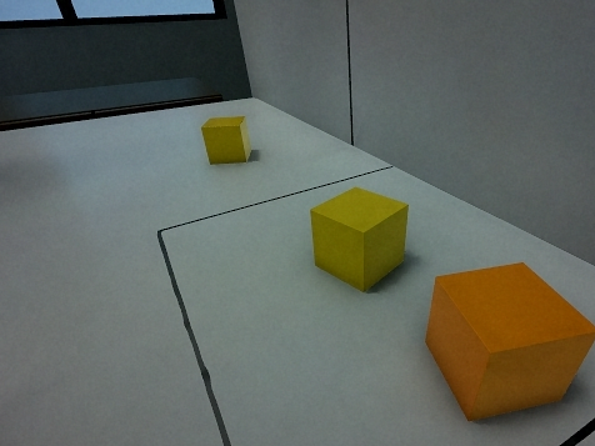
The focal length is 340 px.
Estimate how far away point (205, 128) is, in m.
0.357
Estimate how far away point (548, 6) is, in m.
0.183
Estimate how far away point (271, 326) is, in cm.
17.6
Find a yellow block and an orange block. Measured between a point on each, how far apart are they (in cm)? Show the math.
Yellow block: at (229, 140), depth ≈ 36.5 cm
Orange block: at (495, 349), depth ≈ 11.0 cm
Gap across the image ≈ 21.9 cm
Depth gap = 36.5 - 11.0 = 25.5 cm
Straight-line distance = √(gap across the image² + depth gap²) = √(21.9² + 25.5²) = 33.6 cm
